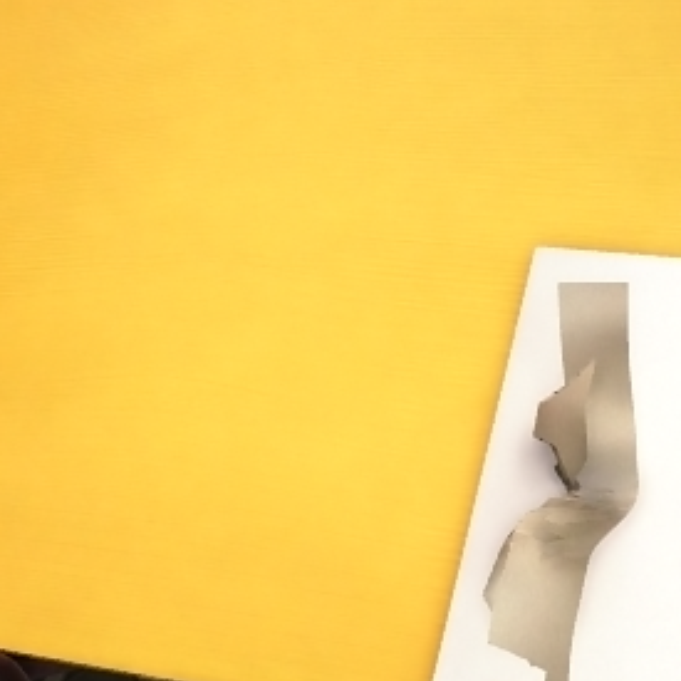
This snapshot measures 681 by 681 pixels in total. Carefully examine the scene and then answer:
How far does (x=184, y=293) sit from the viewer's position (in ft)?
1.881

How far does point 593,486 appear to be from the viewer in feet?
1.217

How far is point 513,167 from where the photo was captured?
531 mm

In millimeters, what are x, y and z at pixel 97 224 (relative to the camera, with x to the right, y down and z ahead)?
(-185, -88, 648)

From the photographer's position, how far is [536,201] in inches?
19.97

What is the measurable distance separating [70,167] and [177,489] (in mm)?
345

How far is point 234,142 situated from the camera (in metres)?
0.649

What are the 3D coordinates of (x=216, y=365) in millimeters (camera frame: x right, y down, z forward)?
(-79, 19, 526)

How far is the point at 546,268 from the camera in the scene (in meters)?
0.465

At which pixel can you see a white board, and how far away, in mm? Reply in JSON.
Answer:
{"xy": [677, 387], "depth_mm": 391}

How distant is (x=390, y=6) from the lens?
682mm

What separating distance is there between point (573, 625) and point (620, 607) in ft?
0.081

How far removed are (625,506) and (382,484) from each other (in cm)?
14.0

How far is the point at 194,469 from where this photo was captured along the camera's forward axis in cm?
48.6
